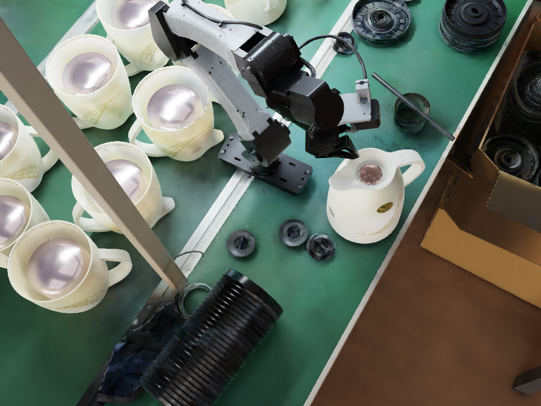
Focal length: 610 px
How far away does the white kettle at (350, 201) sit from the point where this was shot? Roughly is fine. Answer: Maybe 110 cm.
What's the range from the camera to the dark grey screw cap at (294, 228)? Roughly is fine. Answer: That's 125 cm.
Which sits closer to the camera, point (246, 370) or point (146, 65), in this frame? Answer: The nearer one is point (246, 370).
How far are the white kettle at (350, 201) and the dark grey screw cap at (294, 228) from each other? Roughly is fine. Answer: It comes to 19 cm.
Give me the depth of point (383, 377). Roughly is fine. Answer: It's roughly 183 cm from the lens.
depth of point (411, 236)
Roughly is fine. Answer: 200 cm, roughly.
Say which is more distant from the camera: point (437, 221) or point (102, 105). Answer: Point (437, 221) sits farther back.
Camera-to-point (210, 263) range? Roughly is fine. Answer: Estimated at 124 cm.
